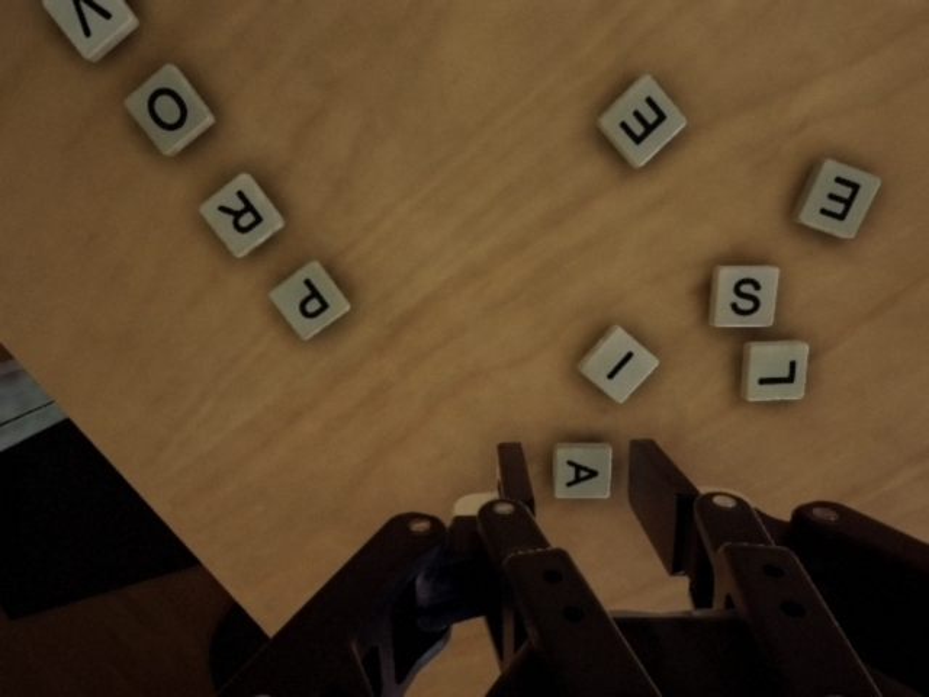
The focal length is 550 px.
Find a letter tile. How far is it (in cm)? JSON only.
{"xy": [581, 471], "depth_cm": 18.2}
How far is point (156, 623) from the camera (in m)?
1.074
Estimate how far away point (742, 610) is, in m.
0.086
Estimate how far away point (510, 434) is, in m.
0.185
